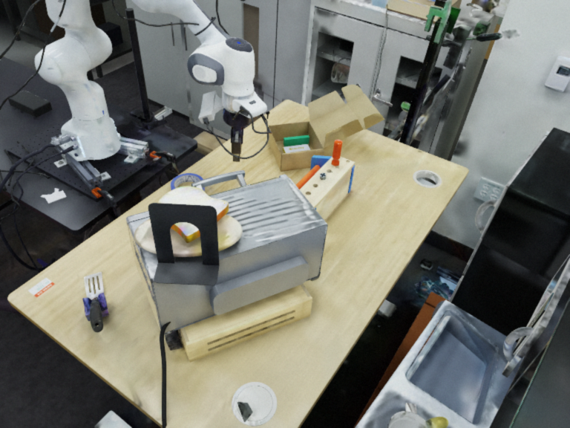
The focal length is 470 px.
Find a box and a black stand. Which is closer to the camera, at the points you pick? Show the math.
Box: at (332, 115), depth ≈ 163.1 cm
Black stand: at (206, 218), depth ≈ 83.6 cm
Comparison: 83.6 < 163.1
Closer to the camera: black stand
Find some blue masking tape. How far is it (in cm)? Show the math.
Pixel: (194, 177)
Edges: (170, 183), (198, 174)
Apparent size = √((198 - 170)² + (183 - 174)²) = 29 px
True size ≈ 8.9 cm
Depth = focal length · true size / apparent size = 470 · 8.9 / 29 = 144.2 cm
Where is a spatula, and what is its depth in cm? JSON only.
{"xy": [93, 302], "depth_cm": 108.8}
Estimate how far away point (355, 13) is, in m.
2.08
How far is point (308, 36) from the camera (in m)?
2.27
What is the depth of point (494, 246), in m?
1.01
